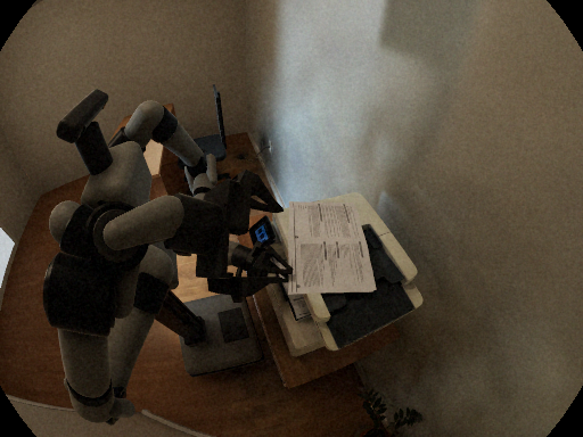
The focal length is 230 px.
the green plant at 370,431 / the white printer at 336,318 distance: 107.8 cm
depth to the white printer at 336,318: 49.9 cm
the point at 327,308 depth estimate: 48.6 cm
